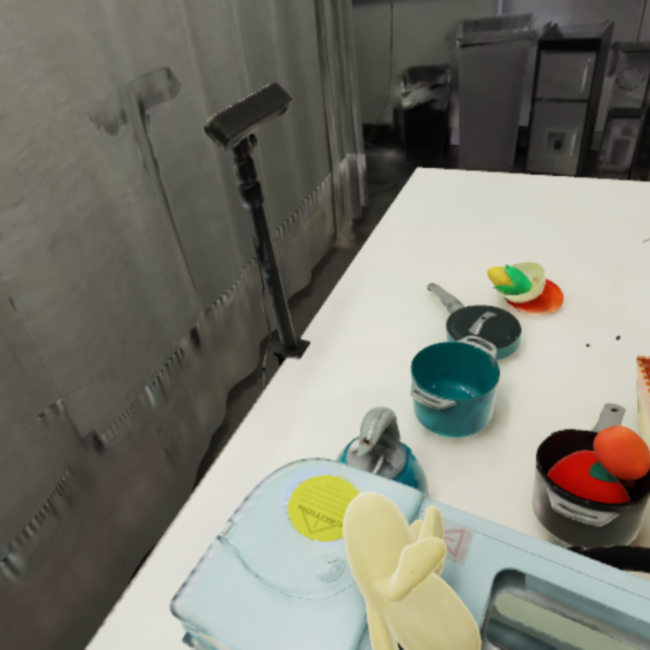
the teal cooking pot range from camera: 83.3 cm
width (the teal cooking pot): 10.8 cm
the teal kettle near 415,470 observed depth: 66.3 cm
